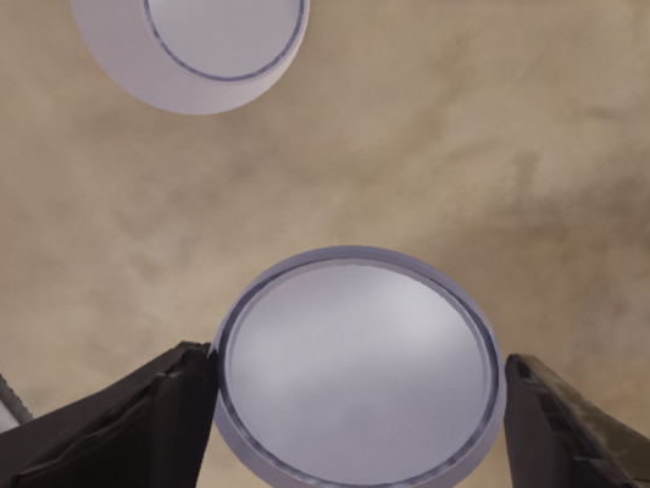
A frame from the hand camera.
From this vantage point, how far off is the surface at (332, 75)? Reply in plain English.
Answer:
I'd estimate 8.7 inches.
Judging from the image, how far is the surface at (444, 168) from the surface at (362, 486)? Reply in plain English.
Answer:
My estimate is 4.4 inches.
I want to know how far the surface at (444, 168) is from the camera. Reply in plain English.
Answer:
Its depth is about 9.0 inches.
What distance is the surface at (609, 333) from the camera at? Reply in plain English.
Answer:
The surface at (609, 333) sits about 9.6 inches away.
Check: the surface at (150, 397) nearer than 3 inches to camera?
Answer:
no
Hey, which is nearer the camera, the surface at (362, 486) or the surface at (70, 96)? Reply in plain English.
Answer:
The surface at (362, 486) is nearer.
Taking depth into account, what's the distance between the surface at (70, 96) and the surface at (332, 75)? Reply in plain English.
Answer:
The distance is about 3.4 inches.
